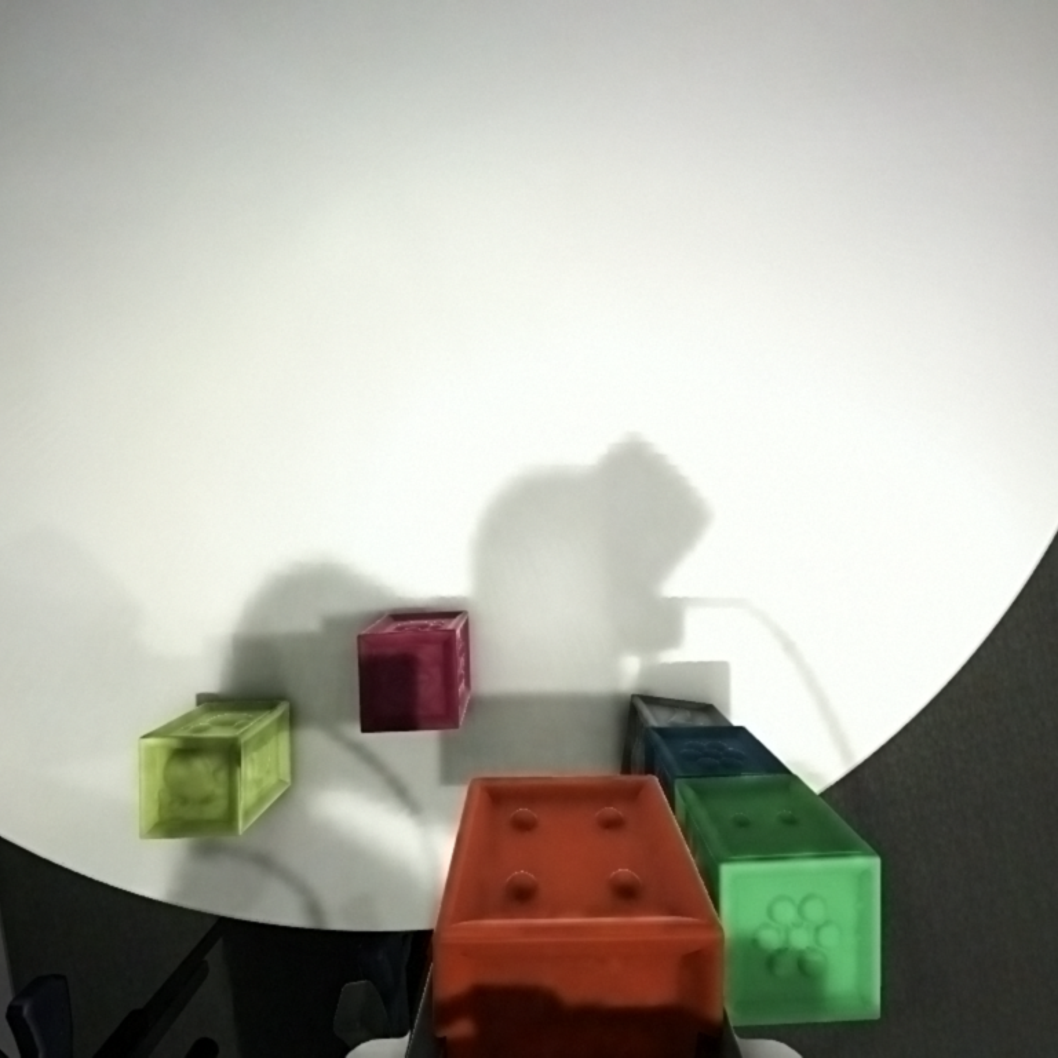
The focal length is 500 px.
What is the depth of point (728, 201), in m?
0.321
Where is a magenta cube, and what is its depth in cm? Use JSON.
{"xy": [413, 688], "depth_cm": 26.9}
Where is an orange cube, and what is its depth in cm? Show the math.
Pixel: (605, 937)
Edges: (437, 916), (717, 916)
Span in pixels = 717 - 437 = 280 px
Physical span ≈ 5.3 cm
Distance = focal length × physical span / span in pixels = 500 × 5.3 / 280 = 9.5 cm
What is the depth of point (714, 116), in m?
0.320
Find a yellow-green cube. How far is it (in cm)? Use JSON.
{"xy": [181, 791], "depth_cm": 26.7}
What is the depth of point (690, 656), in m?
0.322
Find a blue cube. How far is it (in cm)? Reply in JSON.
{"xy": [748, 754], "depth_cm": 24.2}
